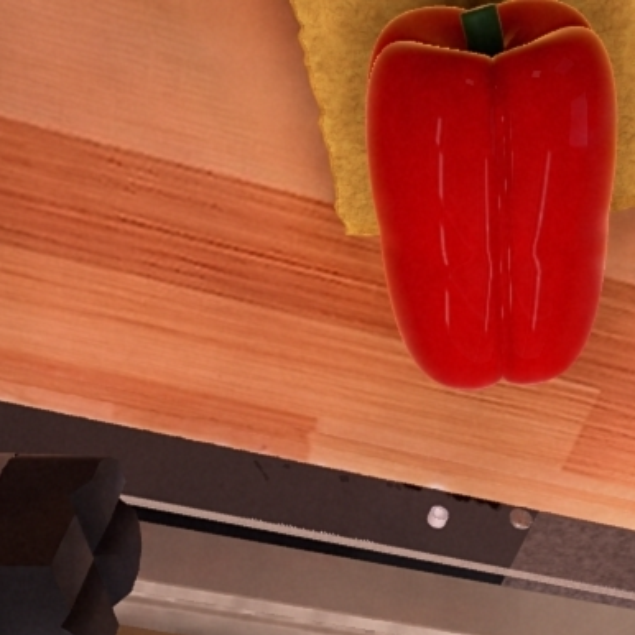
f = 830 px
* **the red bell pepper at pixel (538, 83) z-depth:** 0.126m
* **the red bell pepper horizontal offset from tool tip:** Right by 0.015m
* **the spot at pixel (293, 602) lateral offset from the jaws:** Left by 0.059m
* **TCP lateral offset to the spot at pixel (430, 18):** Left by 0.002m
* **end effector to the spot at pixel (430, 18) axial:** 0.087m
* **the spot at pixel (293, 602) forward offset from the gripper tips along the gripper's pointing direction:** 0.141m
